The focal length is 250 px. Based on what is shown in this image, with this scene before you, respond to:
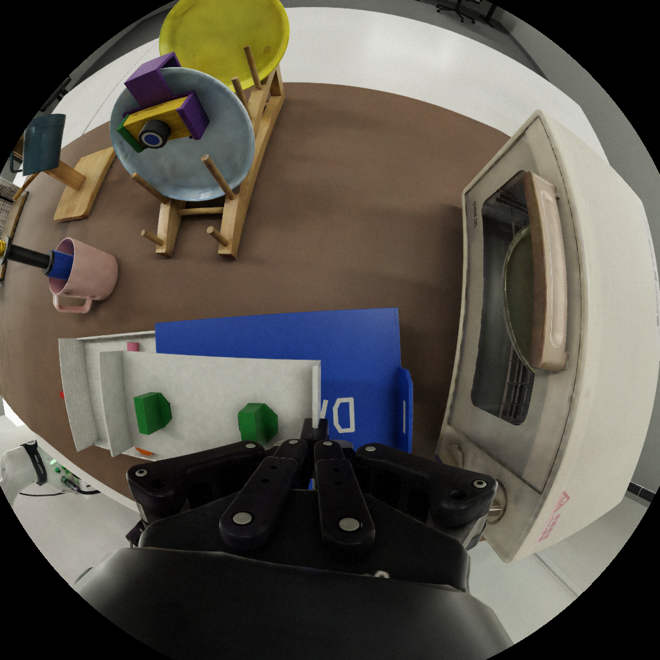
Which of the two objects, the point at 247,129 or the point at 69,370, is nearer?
the point at 247,129

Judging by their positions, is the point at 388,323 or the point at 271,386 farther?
the point at 388,323

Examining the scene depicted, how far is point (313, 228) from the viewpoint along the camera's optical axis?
296mm

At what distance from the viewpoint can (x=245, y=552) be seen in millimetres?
39

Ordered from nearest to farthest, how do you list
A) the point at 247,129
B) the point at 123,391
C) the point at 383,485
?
1. the point at 383,485
2. the point at 123,391
3. the point at 247,129

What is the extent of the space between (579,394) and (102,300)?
55.5 centimetres

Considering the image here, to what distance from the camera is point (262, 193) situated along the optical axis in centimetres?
29.5

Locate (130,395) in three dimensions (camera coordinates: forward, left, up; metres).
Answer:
(0.155, 0.163, -0.053)

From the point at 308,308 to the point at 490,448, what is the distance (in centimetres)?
24.2

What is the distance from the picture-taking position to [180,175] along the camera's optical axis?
23.5 cm

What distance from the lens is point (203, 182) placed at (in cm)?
25.0

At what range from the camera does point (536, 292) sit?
114mm

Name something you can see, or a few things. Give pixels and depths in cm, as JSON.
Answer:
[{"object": "wooden plate rack", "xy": [170, 221], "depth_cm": 26.7}, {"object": "pink mug", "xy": [97, 266], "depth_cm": 23.8}, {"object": "white oven", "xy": [553, 408], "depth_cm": 11.1}, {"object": "wooden mug tree", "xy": [85, 196], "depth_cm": 27.4}, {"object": "small green block", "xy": [157, 418], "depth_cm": 14.6}]

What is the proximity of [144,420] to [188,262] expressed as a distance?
0.23 m

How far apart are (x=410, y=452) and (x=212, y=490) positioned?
0.545 feet

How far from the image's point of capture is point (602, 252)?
0.09 m

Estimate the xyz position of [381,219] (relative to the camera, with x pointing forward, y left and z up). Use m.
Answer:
(0.297, -0.066, 0.142)

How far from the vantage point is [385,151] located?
0.30 metres
